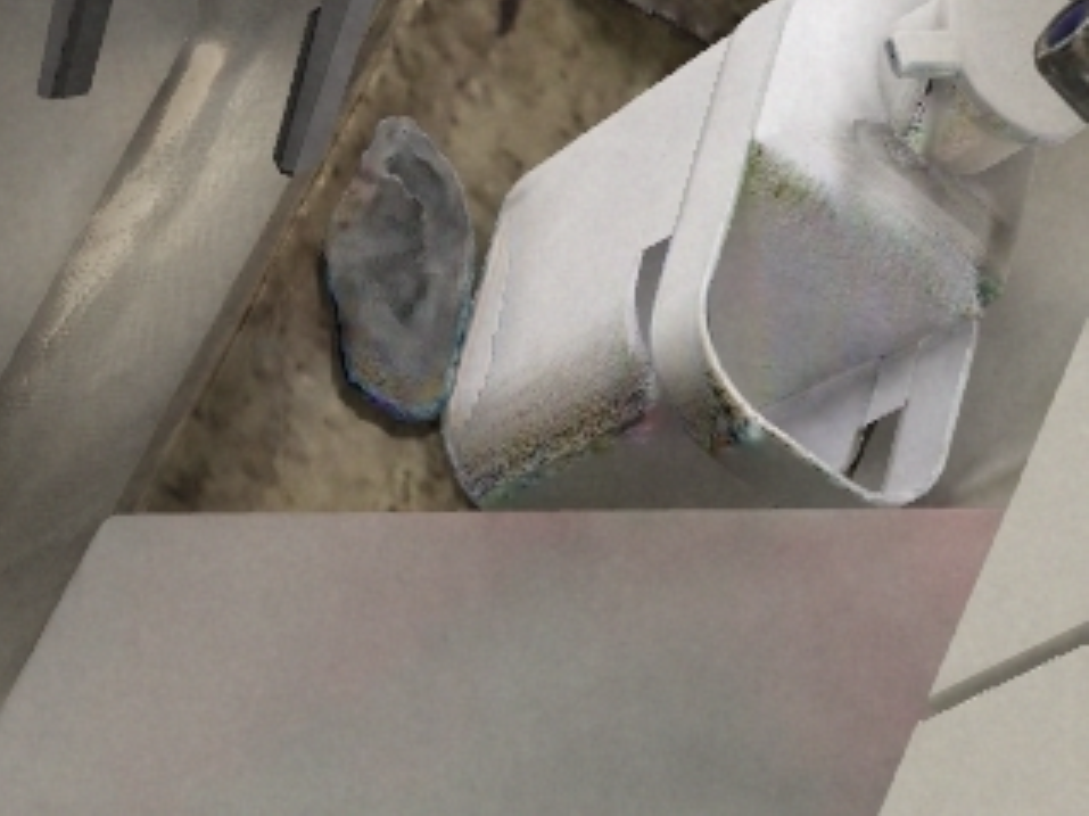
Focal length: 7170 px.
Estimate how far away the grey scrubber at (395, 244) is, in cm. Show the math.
True size ~ 8.8 cm
Edges: (375, 137), (430, 419)
Size in the image = sqrt((430 - 375)**2 + (419 - 137)**2) = 287 px
Distance = focal length * true size / size in the image = 7170 * 8.8 / 287 = 219.8 cm
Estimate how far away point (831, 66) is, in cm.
202.7
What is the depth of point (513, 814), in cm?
183.2
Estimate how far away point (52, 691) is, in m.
1.936
